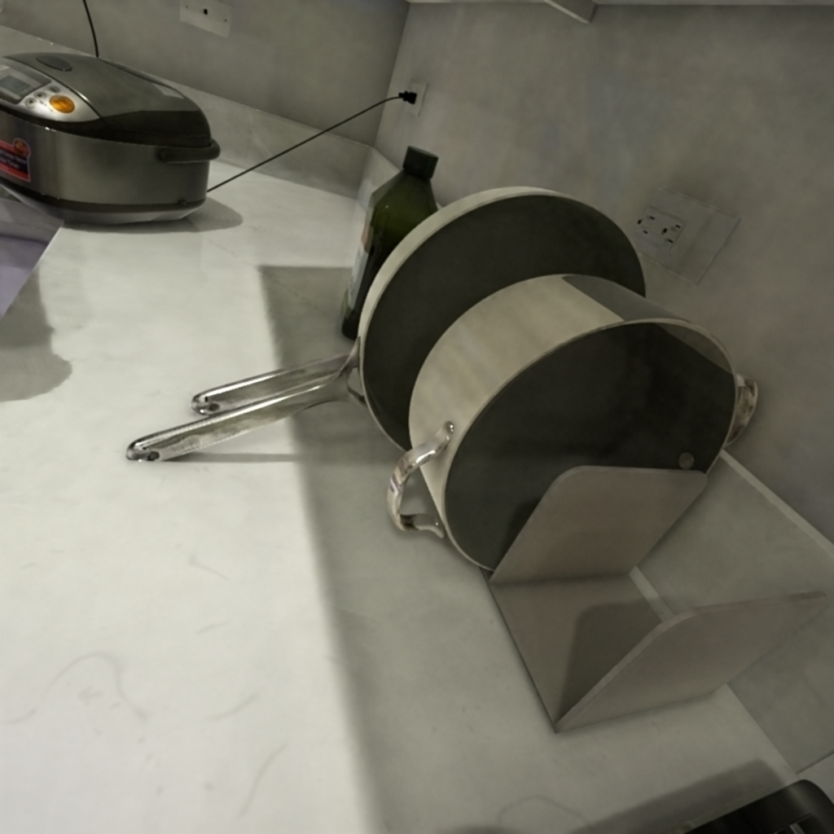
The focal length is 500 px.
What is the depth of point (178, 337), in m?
0.615
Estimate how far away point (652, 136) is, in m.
0.589
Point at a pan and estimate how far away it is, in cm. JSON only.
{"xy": [256, 385], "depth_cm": 51.9}
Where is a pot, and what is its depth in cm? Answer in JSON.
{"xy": [674, 392], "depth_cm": 48.3}
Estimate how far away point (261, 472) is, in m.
0.475
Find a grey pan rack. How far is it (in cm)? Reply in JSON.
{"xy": [577, 556], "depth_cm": 46.3}
